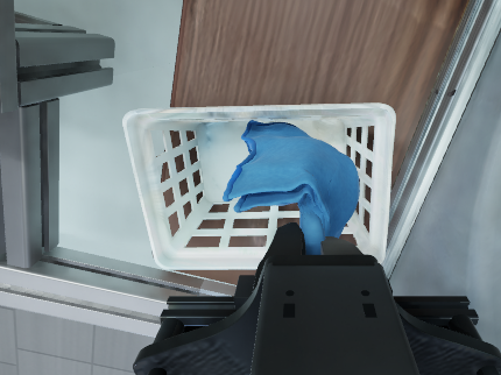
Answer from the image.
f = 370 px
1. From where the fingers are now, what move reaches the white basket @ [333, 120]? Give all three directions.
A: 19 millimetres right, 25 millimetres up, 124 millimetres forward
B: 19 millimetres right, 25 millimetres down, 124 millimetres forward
A: 19 millimetres right, 25 millimetres up, 124 millimetres forward
